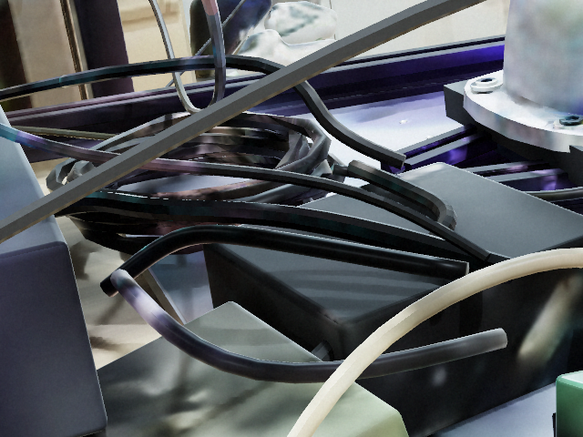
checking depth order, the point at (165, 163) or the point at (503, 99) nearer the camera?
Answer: point at (165, 163)
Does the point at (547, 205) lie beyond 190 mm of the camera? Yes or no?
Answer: yes
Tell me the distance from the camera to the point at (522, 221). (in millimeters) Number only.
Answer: 435
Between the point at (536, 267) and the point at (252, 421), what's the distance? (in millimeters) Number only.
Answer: 130
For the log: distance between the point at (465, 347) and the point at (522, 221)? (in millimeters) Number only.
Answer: 106
